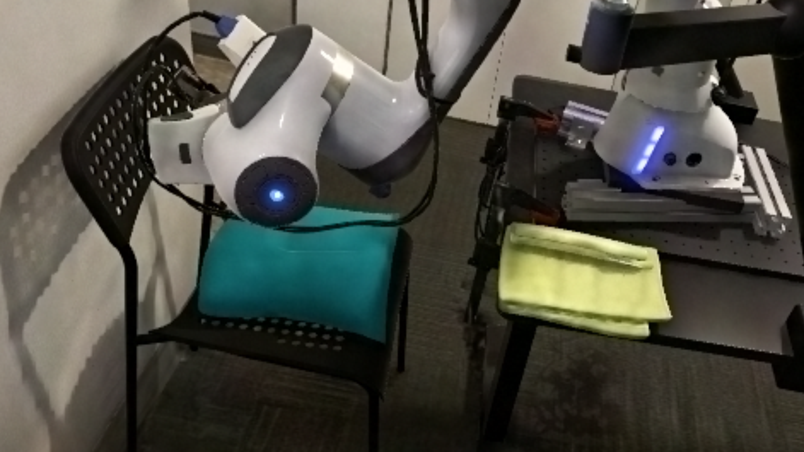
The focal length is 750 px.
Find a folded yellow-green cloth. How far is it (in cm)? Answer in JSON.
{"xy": [608, 294], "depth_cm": 94.2}
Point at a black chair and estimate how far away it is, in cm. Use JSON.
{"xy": [349, 364], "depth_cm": 116.8}
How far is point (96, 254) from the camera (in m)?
1.218
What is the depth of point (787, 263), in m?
1.064
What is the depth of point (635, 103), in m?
1.028
